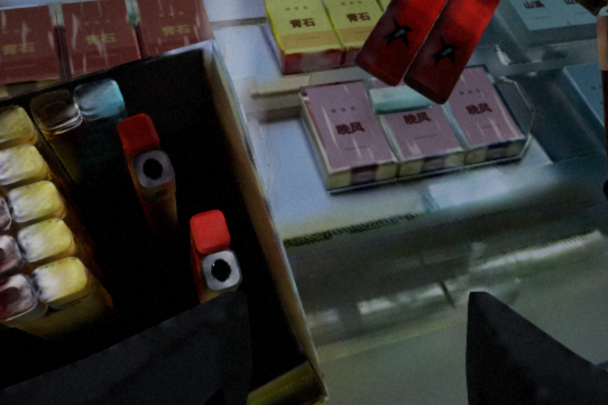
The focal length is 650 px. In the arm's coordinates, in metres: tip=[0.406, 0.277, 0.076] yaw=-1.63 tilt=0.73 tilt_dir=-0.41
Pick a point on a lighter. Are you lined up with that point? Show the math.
Lighter: at (76, 120)
Going straight down, the gripper lands at: (259, 348)
Gap right in the picture: about -0.061 m
Gap up in the picture: about 0.059 m
Picture right, in the arm's axes = (cos(yaw), sin(yaw)) = (cos(-1.63), sin(-1.63)) = (-0.059, -0.998)
Picture up, in the arm's axes = (-sin(yaw), cos(yaw)) = (0.998, -0.059)
Move = gap right * picture right + gap up * picture up = -0.061 * (-0.059, -0.998) + 0.059 * (0.998, -0.059) = (0.062, 0.057) m
New position = tip + move = (0.406, 0.277) + (0.062, 0.057) = (0.468, 0.334) m
Distance to move = sqrt(0.062^2 + 0.057^2) = 0.084 m
Lined up (within 0.02 m)? 0.084 >= 0.02, so no
